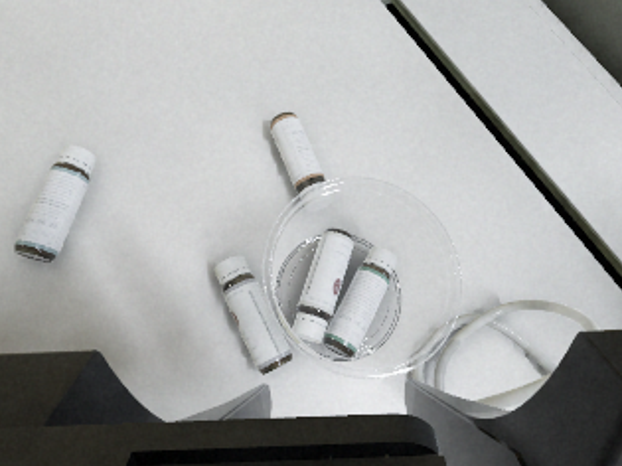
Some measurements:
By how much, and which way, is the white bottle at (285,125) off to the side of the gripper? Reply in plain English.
My estimate is 0.032 meters left.
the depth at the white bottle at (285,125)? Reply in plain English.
0.314 meters or so.
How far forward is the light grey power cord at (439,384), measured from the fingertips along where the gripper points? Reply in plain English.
0.082 meters forward.
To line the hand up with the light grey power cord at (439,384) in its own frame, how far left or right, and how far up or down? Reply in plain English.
Move the gripper 0.073 meters right and 0.096 meters down.
